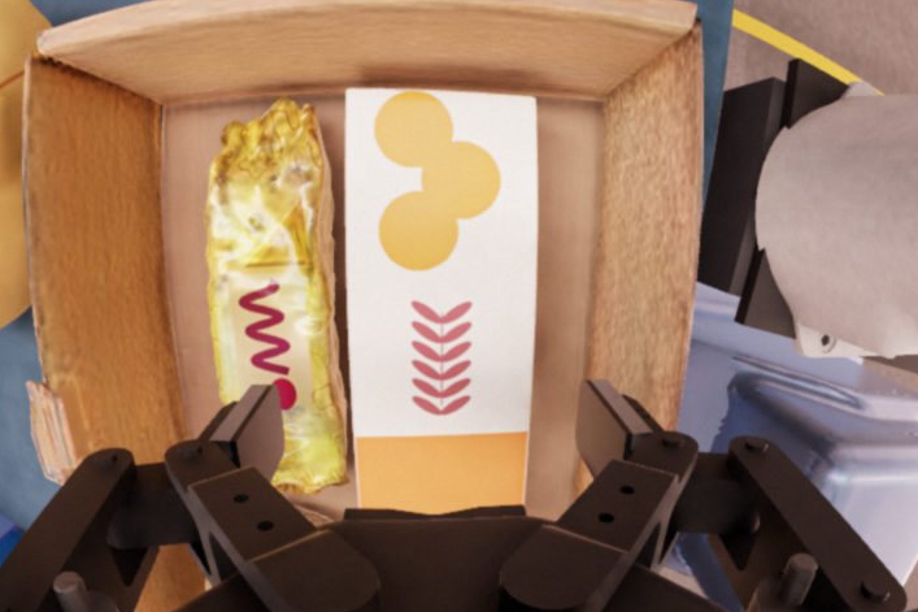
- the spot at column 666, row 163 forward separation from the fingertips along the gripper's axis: 5 centimeters.
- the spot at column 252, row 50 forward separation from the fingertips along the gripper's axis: 7 centimeters.
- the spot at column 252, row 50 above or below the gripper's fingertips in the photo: Above.
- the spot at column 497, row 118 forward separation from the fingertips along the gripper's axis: 9 centimeters.
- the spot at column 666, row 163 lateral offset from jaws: Right: 9 centimeters.
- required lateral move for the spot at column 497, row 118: Right.
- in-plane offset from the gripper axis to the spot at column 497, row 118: Right: 3 centimeters, up: 9 centimeters.
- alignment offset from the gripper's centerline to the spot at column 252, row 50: Left: 7 centimeters, up: 12 centimeters.
